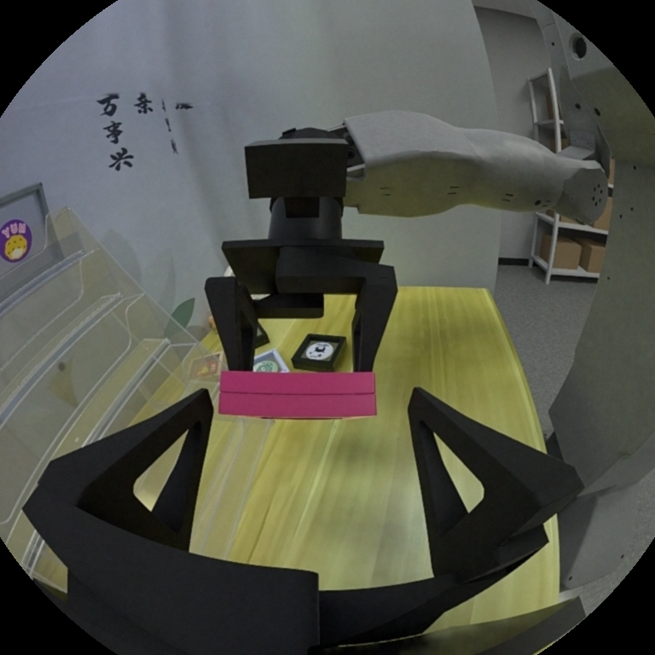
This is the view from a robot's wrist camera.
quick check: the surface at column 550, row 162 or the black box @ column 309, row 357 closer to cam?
The surface at column 550, row 162
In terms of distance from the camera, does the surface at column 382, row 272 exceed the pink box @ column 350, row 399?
Yes
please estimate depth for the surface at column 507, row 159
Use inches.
Approx. 7.7 in
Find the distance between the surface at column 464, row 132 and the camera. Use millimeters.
Approx. 202 mm
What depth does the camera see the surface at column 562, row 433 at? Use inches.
Approx. 10.6 in
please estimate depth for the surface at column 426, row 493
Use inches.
Approx. 3.3 in
